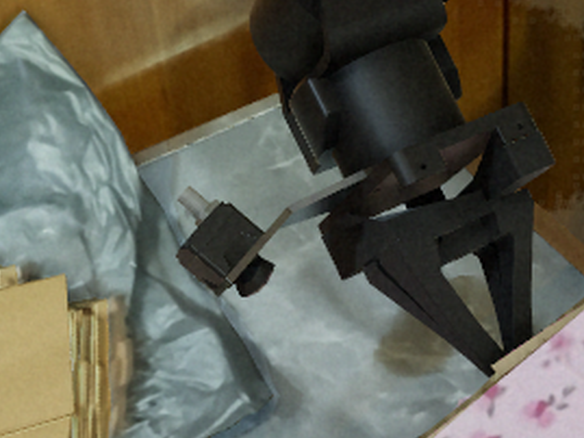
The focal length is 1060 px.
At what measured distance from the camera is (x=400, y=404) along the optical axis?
519 mm

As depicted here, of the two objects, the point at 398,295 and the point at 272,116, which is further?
the point at 272,116

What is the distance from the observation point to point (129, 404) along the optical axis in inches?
20.82

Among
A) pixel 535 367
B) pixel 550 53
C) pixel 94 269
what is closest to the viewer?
pixel 535 367

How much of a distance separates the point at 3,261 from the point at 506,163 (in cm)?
33.4

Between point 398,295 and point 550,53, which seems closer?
point 398,295

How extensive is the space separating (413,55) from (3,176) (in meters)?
0.30

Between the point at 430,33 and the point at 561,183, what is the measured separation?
0.62 metres

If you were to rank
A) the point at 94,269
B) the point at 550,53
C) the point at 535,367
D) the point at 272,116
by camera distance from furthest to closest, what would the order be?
the point at 550,53 → the point at 272,116 → the point at 94,269 → the point at 535,367

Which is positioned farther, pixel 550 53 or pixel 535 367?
pixel 550 53

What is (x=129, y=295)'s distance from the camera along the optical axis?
58.3cm

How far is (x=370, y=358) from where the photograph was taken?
0.54 m

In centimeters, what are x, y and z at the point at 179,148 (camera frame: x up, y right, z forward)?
(4.5, -7.2, 69.0)

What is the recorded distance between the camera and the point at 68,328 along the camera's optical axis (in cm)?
55.8

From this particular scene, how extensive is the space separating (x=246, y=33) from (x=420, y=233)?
35.8 centimetres

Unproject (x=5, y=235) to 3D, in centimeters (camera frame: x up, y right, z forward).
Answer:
(-1.0, -16.4, 62.4)

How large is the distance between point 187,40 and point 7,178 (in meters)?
0.16

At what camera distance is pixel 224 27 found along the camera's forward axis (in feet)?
2.37

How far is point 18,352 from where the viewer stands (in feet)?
1.80

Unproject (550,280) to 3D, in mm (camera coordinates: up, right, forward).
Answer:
(-33, 140, 565)

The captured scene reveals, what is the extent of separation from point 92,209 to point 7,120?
0.07m

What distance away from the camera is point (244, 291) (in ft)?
1.34

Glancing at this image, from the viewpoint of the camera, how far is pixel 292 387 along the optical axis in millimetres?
536
